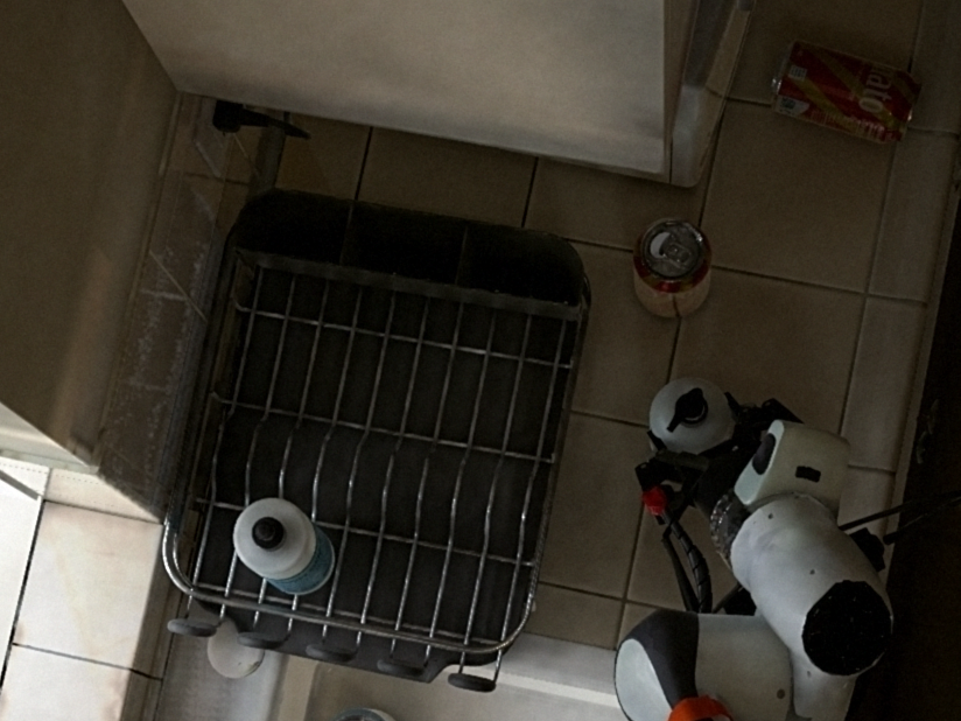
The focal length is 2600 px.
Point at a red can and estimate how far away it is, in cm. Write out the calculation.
Location: (857, 92)
Edges: (775, 71), (913, 113)
Span in pixels = sqrt((913 - 775)^2 + (113 - 71)^2) = 144 px
Actual span ≈ 12.2 cm
Distance from the camera = focal length * actual span / span in pixels = 2600 * 12.2 / 144 = 220.3 cm
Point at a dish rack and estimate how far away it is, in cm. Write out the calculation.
Location: (434, 398)
Edges: (188, 418), (556, 488)
Span in pixels = sqrt((556 - 188)^2 + (488 - 418)^2) = 375 px
Actual span ≈ 32.6 cm
Distance from the camera = focal length * actual span / span in pixels = 2600 * 32.6 / 375 = 226.0 cm
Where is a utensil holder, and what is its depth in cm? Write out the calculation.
Location: (287, 223)
Edges: (235, 220), (584, 280)
Span in pixels = sqrt((584 - 235)^2 + (280 - 220)^2) = 354 px
Actual span ≈ 30.3 cm
Distance from the camera = focal length * actual span / span in pixels = 2600 * 30.3 / 354 = 222.5 cm
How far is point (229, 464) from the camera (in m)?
2.32
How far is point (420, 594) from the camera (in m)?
2.27
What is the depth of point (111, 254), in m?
1.93
